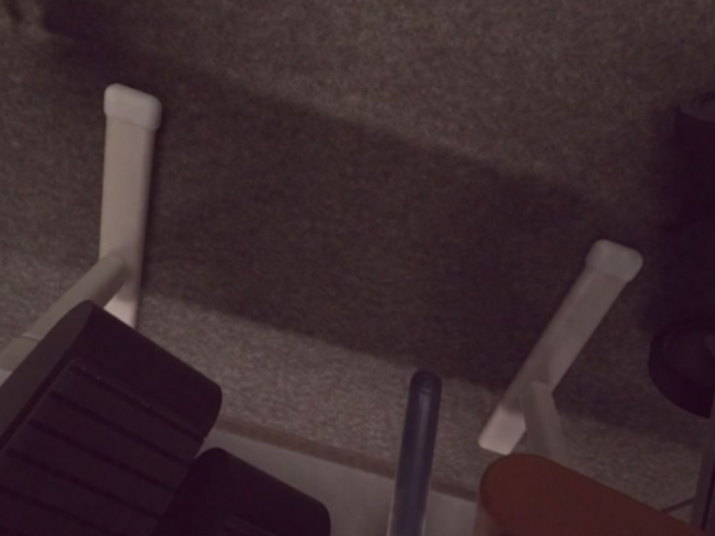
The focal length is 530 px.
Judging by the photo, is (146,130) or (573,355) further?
(573,355)

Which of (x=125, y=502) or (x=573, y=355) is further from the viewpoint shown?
(x=573, y=355)

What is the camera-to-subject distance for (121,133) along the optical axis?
2.323 ft

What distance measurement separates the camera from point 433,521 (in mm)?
114

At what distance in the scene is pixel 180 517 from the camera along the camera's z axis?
79mm

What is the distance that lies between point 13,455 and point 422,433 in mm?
50

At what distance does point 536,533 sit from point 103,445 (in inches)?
2.19

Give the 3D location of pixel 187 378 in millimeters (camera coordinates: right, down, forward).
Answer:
(-24, 16, 75)

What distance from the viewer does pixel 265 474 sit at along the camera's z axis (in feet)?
0.278

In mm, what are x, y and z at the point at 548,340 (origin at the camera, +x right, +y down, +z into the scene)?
(291, 110, 813)

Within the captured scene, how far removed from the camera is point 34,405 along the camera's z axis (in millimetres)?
61

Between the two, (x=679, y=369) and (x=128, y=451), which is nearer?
(x=128, y=451)

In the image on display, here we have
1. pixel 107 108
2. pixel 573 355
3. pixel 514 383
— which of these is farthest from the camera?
pixel 514 383

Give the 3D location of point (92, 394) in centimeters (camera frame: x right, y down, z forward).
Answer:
(-3.1, 1.5, 6.3)

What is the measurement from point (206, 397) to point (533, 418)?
2.648 ft

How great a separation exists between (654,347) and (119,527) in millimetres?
819

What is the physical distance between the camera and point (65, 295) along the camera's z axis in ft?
2.322

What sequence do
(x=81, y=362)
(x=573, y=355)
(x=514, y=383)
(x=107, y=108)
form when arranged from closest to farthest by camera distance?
(x=81, y=362) → (x=107, y=108) → (x=573, y=355) → (x=514, y=383)

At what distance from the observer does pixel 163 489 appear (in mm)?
70

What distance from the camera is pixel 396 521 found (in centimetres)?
8.7

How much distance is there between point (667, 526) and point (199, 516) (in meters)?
0.064

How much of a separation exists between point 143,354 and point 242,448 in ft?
0.173

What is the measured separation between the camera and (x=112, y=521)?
6.5 centimetres
